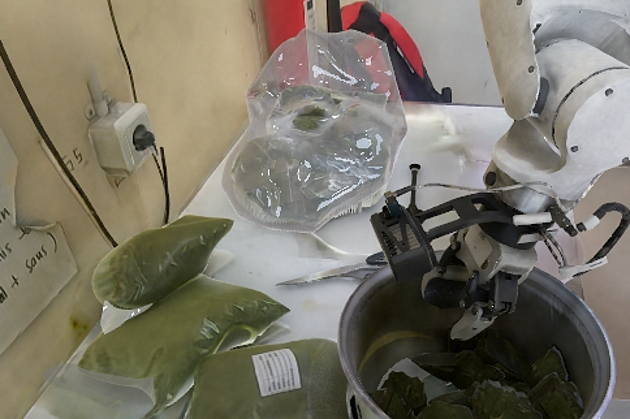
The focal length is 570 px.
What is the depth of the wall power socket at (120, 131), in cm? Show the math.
Real size ≈ 9.4 cm
Opposite edges: (112, 108), (135, 170)
Size in the image = √((135 - 112)² + (170 - 108)²) = 66 px
Depth = focal length × real size / size in the image = 570 × 9.4 / 66 = 81.2 cm
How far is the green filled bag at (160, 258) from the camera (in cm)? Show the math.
Real size ≈ 19.0 cm
Opposite edges: (97, 299), (224, 218)
Size in the image = √((224 - 97)² + (299 - 218)²) = 151 px
Depth = focal length × real size / size in the image = 570 × 19.0 / 151 = 71.7 cm
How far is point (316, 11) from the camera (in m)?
1.646
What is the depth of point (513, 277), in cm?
50.3
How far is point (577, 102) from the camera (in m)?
0.402
